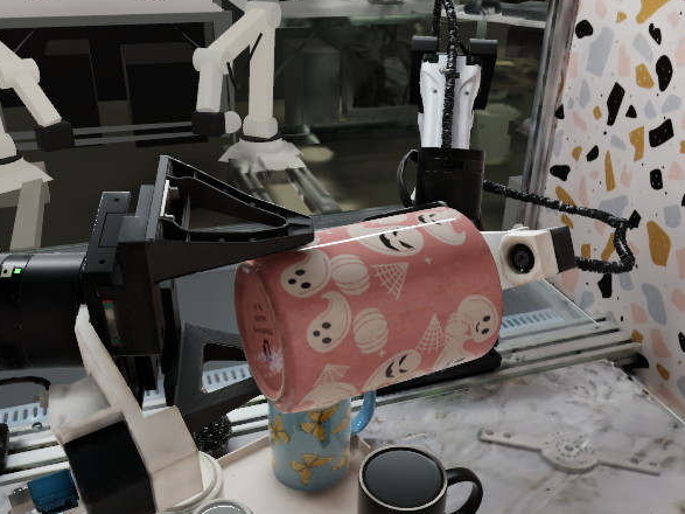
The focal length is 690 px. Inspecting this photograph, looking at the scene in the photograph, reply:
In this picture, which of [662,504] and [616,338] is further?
[616,338]

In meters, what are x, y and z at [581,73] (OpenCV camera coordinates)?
(0.359, -0.276, 1.033)

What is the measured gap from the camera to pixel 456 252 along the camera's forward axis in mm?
344

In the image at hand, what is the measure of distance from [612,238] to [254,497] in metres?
0.636

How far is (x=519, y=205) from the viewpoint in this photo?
1.197 meters

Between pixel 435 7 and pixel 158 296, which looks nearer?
pixel 158 296

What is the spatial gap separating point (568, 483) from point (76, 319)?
0.604 meters

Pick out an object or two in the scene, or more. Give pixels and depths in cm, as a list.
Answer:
- pink mug (292, 303): 30.8 cm

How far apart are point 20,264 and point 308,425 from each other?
40.3cm

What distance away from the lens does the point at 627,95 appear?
950 millimetres

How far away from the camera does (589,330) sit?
39.71 inches

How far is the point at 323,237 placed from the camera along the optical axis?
0.339 m

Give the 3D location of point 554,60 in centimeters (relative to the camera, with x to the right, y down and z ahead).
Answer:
(32.4, -30.0, 105.0)

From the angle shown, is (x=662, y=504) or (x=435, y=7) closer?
(x=662, y=504)

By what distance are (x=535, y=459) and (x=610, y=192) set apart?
435 millimetres

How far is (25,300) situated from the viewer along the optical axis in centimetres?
31.5

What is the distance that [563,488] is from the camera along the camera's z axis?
732 millimetres

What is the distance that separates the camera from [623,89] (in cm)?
95.5
